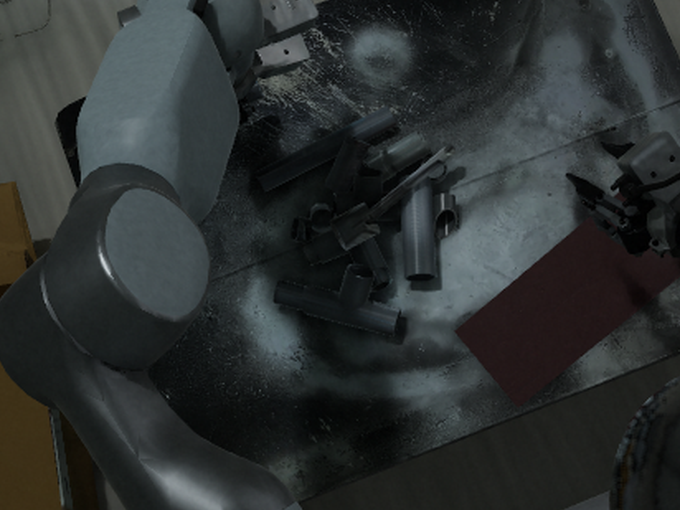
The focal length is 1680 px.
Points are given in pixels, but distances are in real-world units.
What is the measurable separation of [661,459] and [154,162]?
0.499 m

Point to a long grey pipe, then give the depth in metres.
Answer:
(289, 170), 1.611 metres

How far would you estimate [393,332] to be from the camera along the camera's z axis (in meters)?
1.559

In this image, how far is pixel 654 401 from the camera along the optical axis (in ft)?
2.354

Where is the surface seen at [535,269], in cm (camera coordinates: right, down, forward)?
(18.5, 1.4, 158.3)

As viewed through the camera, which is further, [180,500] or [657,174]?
[657,174]

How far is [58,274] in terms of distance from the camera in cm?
97.3

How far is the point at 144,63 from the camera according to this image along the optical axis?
115.5 cm

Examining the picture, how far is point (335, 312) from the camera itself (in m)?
1.564

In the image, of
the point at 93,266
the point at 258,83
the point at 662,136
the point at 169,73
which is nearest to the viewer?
the point at 93,266

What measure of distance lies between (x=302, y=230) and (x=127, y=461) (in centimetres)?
64.2

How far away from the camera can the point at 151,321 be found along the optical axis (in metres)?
0.962

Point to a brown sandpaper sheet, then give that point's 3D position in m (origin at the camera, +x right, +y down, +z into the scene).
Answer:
[591, 263], at (0.238, 0.008, 1.580)

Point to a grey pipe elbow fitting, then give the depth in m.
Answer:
(329, 250), 1.581 m

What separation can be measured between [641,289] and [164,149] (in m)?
0.623

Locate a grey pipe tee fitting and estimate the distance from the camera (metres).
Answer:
(354, 299), 1.555 metres

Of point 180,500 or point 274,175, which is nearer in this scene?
point 180,500

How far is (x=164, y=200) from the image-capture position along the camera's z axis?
102.5 centimetres

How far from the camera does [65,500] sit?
1644 millimetres

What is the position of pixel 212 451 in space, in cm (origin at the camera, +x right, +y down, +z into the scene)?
(-7.5, 11.5, 98.7)

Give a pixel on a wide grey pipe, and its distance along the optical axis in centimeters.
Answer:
[415,205], 158.0 centimeters
